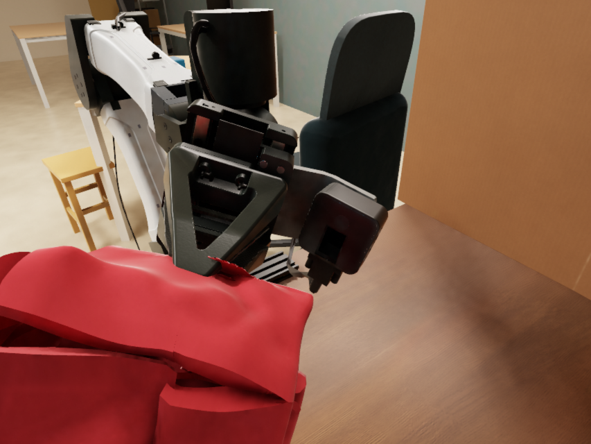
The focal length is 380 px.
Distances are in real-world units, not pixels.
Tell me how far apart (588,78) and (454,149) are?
0.823ft

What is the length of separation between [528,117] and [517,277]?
0.29m

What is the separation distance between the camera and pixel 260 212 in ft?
0.64

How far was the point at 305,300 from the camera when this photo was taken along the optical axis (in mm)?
173

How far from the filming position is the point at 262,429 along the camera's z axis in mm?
120

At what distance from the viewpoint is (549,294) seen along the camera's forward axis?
66.7 cm

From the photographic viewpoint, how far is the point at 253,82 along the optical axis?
0.27 metres

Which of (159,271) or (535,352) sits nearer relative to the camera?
(159,271)

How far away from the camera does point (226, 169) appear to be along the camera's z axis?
0.21m

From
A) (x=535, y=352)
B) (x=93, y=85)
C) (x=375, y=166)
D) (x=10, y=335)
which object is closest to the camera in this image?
(x=10, y=335)

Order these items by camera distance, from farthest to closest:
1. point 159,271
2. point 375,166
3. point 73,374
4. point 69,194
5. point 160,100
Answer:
1. point 69,194
2. point 375,166
3. point 160,100
4. point 159,271
5. point 73,374

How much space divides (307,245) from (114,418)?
0.15 metres

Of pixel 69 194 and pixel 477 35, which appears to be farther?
pixel 69 194

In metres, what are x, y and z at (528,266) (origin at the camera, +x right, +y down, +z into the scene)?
(0.443, 0.084, 0.725)

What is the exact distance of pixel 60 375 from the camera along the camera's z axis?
10.4cm

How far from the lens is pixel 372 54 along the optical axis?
1199 millimetres

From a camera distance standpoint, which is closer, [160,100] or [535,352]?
[160,100]

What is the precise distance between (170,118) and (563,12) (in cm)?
58.8

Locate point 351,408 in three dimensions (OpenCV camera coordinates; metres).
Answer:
(0.073, 0.244, 0.498)

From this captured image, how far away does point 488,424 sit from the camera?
478 mm

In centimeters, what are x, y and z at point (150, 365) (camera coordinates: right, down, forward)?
(-4.5, 4.4, 11.7)

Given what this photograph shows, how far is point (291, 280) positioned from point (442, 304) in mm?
267
